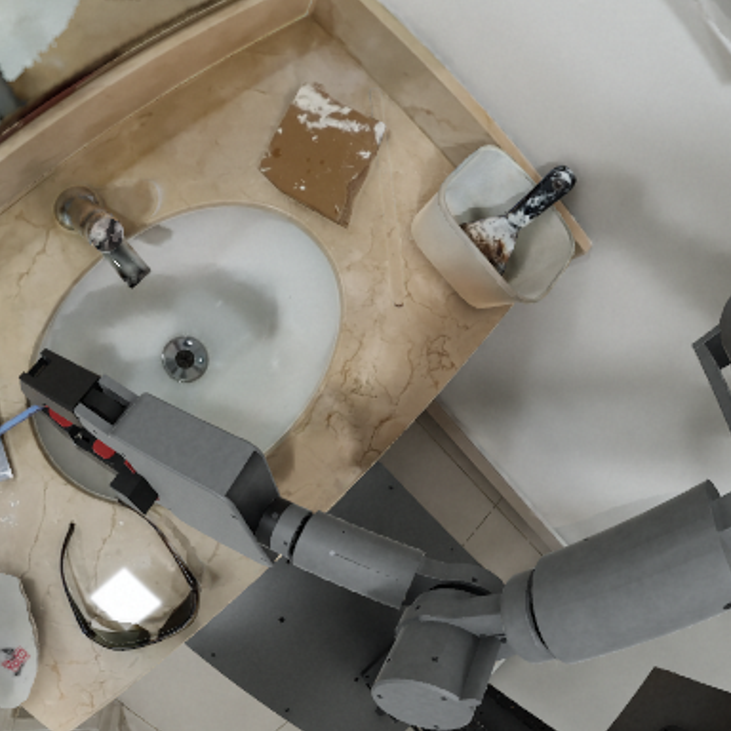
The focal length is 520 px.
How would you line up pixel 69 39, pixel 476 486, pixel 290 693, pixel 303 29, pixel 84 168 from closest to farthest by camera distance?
pixel 69 39 < pixel 84 168 < pixel 303 29 < pixel 290 693 < pixel 476 486

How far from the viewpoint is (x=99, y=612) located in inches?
19.35

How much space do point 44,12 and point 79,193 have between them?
0.749 ft

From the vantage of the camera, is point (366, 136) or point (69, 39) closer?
point (69, 39)

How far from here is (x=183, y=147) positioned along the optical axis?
557mm

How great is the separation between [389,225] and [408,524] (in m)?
0.618

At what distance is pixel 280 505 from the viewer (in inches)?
15.43

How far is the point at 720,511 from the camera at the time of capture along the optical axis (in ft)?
0.689

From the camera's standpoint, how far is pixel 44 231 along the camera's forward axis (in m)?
0.495

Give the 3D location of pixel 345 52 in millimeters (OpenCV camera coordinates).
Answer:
(-23, -436, 642)

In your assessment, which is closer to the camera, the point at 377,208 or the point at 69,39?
the point at 69,39

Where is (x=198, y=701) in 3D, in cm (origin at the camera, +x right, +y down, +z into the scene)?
(-43.2, 95.9, 121.9)

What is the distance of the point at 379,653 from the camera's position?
3.193ft

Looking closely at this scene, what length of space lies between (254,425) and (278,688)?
24.28 inches

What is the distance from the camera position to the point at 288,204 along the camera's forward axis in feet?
1.962

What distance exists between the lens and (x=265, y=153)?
58.8cm

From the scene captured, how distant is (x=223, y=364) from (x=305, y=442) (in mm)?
190

